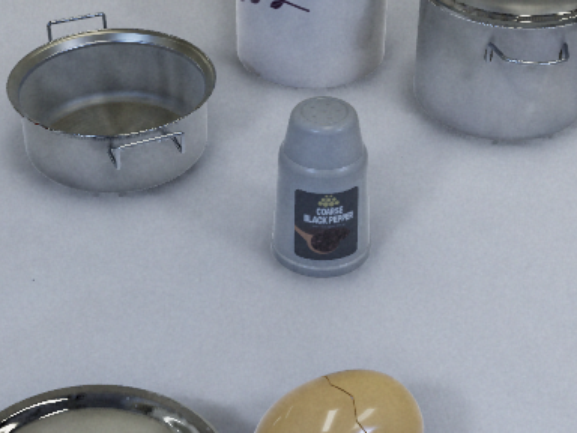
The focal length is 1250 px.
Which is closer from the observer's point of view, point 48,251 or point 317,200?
point 317,200

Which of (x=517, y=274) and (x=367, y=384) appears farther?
(x=517, y=274)

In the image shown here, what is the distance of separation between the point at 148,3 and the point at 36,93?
5.59 inches

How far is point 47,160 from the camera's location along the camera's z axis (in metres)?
0.586

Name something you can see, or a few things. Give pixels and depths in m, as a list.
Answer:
- open steel pot [146, 116]: 0.643 m
- grey bottle [326, 230]: 0.529 m

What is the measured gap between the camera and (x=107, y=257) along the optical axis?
1.814 ft

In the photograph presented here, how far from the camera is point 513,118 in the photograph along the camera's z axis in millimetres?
616

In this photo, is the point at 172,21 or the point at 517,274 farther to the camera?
the point at 172,21

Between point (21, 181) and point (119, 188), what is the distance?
0.167 feet

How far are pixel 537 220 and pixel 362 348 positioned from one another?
0.120 metres

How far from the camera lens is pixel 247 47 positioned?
0.672m

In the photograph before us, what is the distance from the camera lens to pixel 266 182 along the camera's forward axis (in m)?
0.599

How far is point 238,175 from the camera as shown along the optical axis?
60.4 cm

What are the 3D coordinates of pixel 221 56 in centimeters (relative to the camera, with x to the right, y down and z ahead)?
(-3.7, -8.9, 69.5)

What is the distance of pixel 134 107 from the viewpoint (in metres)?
0.650

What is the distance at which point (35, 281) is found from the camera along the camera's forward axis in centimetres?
53.9

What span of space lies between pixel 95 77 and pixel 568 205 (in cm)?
24.8

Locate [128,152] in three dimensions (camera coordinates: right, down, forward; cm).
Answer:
(-7.3, -2.9, 57.3)
